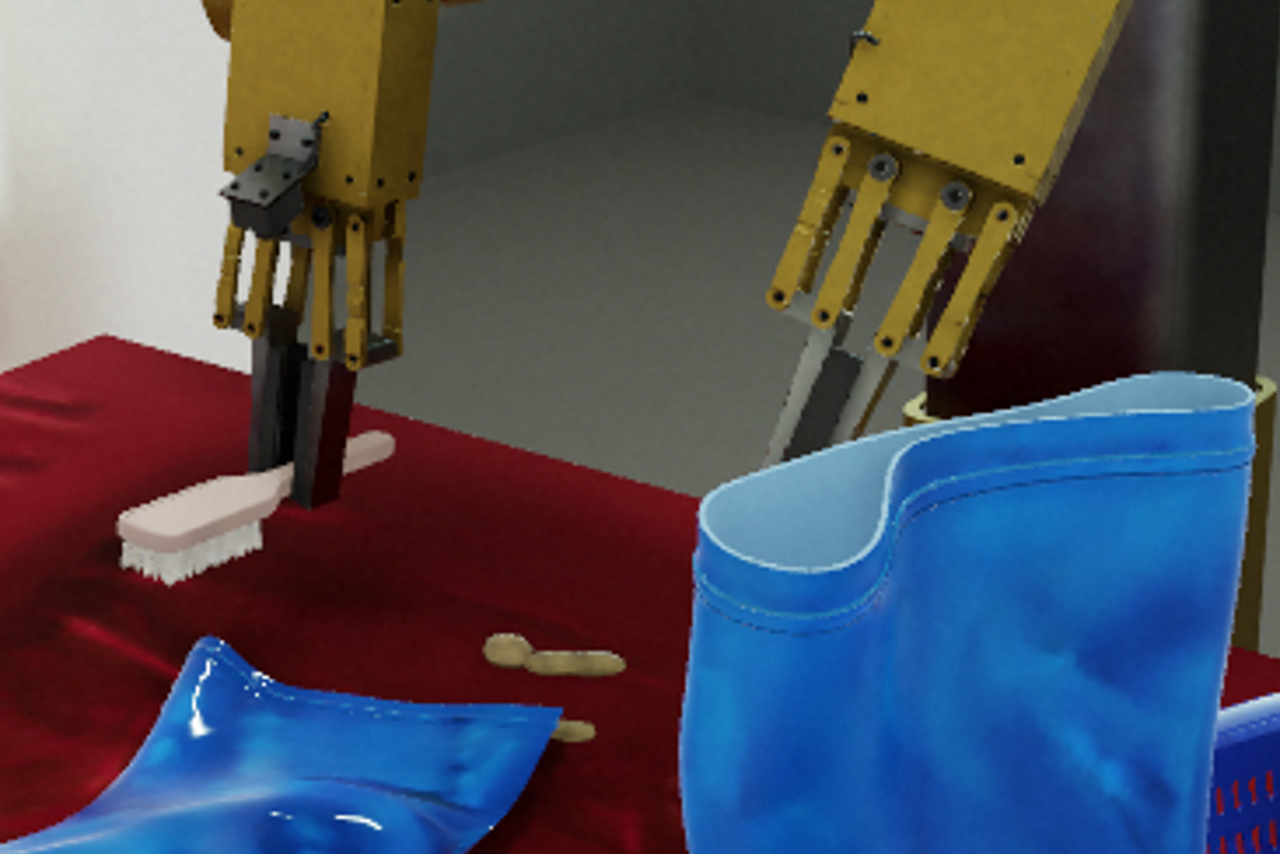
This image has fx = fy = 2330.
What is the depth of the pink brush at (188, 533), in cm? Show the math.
Real span: about 7.3 cm
Endpoints: (123, 557), (279, 500)
Span in pixels = sqrt((279 - 123)^2 + (557 - 500)^2) = 166 px
Distance = focal length * real span / span in pixels = 2330 * 7.3 / 166 = 102.5 cm
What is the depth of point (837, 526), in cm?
56.9
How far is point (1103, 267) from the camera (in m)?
1.194
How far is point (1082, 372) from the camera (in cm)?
122.0
